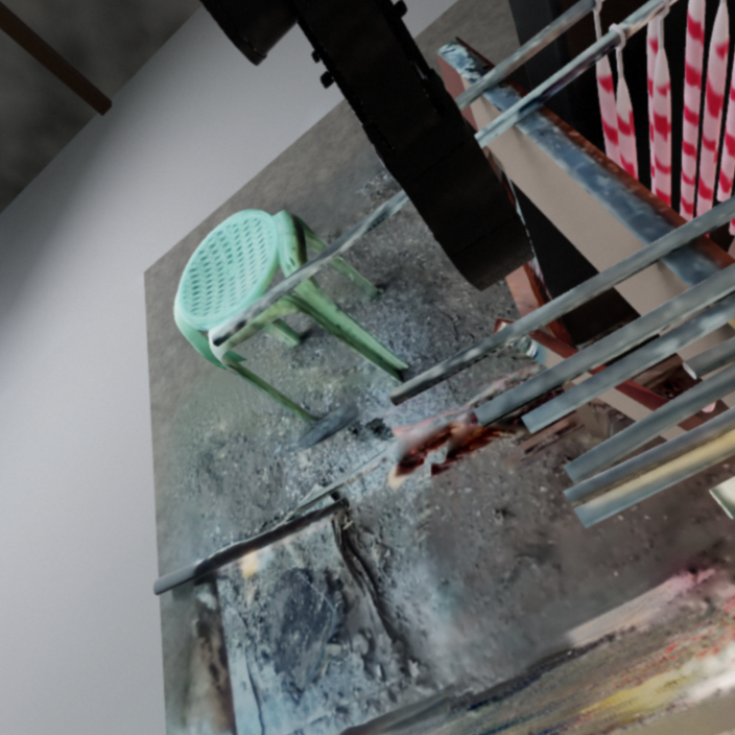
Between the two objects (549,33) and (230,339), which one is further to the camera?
(230,339)

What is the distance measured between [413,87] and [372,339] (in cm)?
91.0

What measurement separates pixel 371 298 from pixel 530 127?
969 millimetres

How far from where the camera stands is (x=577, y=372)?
0.766ft

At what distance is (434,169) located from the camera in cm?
14.0

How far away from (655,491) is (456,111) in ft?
0.57

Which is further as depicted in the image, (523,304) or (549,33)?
(523,304)

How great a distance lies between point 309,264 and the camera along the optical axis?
0.38 meters

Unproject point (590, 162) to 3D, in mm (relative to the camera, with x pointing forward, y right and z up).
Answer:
(291, 140, 129)

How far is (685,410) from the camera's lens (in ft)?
0.67

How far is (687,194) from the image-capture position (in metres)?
0.53

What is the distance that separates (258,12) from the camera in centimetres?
11.8

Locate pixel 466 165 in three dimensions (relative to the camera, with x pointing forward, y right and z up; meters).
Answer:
(0.141, 0.030, 0.061)

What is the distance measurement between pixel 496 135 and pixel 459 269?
22.3 cm

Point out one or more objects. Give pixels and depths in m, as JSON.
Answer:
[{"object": "green plastic seat", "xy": [214, 294], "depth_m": 0.920}, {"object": "grey rod", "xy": [621, 271], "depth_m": 0.245}]

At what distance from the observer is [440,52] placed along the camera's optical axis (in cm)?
41.7

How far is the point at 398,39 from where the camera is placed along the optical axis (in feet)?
0.45

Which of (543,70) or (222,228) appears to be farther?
(222,228)
